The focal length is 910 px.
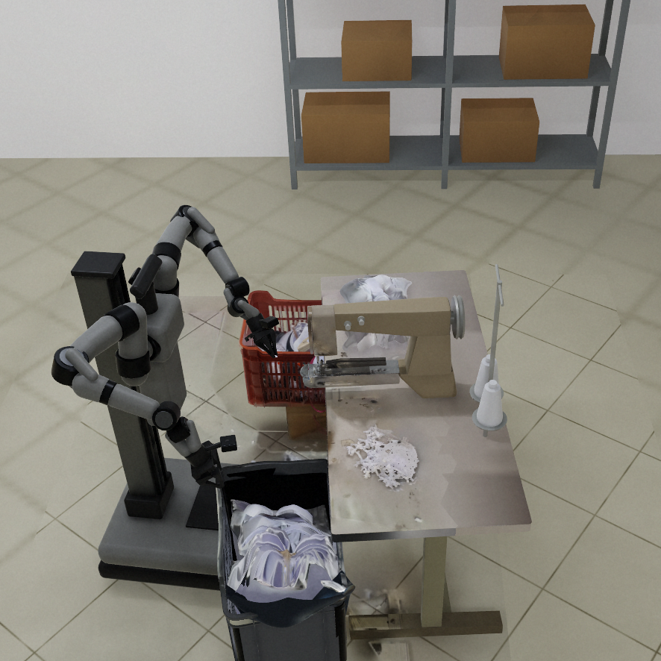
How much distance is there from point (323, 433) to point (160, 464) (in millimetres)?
810

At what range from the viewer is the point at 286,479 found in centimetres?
280.0

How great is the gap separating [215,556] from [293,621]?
777 millimetres

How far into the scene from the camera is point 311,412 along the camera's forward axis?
3636 millimetres

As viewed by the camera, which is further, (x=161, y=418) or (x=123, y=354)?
(x=123, y=354)

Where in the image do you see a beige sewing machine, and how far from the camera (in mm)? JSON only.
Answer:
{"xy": [427, 365], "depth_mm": 2759}

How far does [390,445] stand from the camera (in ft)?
8.799

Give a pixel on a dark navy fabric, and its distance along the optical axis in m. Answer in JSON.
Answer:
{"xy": [295, 610], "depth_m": 2.314}

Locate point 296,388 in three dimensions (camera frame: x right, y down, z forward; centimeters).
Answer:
(-12.9, 22.0, 345.1)

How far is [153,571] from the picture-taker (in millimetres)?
3115

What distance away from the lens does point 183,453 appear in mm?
2378

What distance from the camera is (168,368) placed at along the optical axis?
2.782m

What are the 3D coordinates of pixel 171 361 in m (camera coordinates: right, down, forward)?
(-0.491, 0.096, 2.799)

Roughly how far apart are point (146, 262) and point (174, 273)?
123mm

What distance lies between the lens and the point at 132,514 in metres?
3.184

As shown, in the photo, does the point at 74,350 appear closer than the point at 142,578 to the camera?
Yes

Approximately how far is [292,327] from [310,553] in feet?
4.375

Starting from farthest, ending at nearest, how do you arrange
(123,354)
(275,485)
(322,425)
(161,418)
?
1. (322,425)
2. (275,485)
3. (123,354)
4. (161,418)

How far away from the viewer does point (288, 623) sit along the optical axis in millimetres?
2328

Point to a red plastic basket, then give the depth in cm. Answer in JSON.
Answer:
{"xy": [250, 357], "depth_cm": 336.5}
